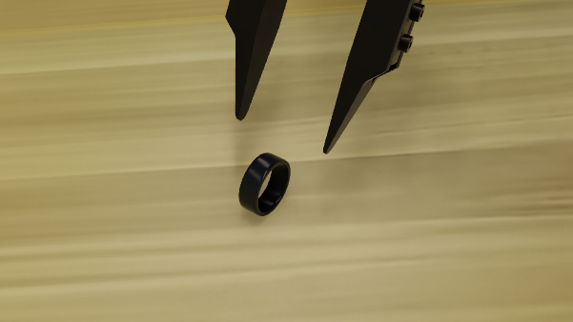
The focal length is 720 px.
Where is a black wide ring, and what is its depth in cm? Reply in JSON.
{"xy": [280, 173], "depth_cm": 27.6}
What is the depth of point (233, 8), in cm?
24.1
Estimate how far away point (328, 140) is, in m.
0.245
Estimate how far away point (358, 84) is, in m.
0.231
